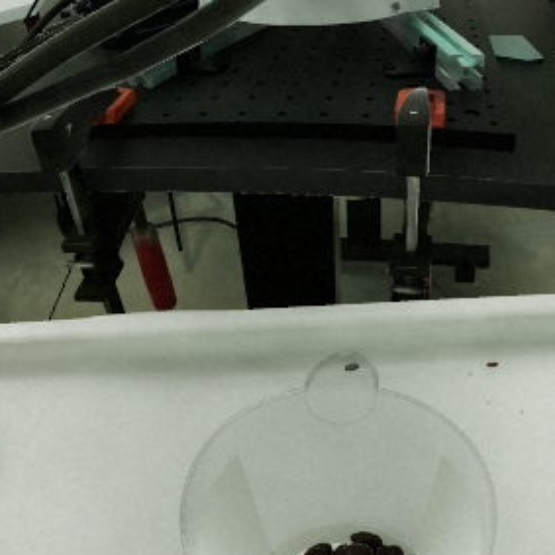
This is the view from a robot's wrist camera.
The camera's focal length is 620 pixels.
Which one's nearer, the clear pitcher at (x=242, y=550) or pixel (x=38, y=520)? clear pitcher at (x=242, y=550)
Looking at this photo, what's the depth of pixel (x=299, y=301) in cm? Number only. 49.6
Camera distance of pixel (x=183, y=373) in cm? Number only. 30.1
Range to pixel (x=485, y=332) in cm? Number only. 28.7
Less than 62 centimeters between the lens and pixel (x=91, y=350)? Yes.
